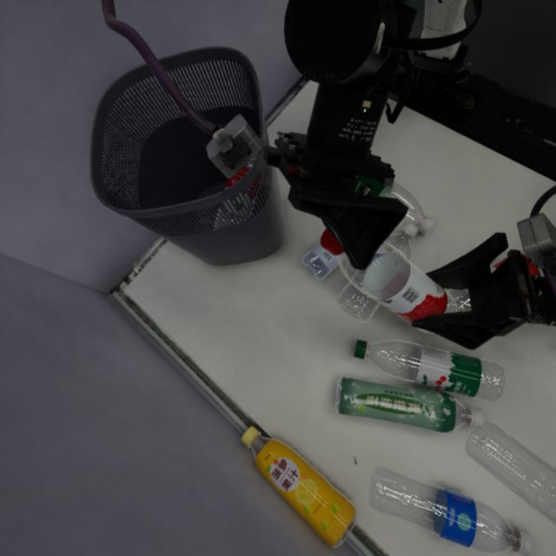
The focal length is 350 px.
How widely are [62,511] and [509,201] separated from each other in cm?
78.3

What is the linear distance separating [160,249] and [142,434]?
45.4cm

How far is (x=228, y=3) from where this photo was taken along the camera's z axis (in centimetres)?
63.1

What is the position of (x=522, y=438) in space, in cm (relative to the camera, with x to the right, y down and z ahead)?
(38.8, 25.5, 55.3)

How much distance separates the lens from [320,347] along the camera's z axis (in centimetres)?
65.1

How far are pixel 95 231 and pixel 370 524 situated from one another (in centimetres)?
72.0

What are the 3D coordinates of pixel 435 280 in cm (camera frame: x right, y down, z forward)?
(21.2, 0.3, 46.8)

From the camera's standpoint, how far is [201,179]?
0.762 meters

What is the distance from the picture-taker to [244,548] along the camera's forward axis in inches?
14.29

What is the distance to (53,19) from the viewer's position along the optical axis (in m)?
0.451

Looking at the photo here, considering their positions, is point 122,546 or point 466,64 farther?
point 466,64

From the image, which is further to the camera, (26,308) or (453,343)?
(453,343)

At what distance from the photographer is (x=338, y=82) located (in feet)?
0.687

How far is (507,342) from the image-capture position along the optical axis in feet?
1.948

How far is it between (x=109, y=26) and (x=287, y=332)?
0.533 metres

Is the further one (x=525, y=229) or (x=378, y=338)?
(x=378, y=338)

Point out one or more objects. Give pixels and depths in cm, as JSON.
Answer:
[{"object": "grey bin", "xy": [173, 154], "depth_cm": 67.0}, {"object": "clear plastic bottle", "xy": [473, 379], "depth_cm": 53.2}, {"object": "green plastic bottle", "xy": [355, 400], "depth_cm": 55.9}, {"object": "yellow plastic bottle", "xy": [279, 465], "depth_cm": 55.3}]

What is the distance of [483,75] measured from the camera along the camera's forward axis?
0.740 metres
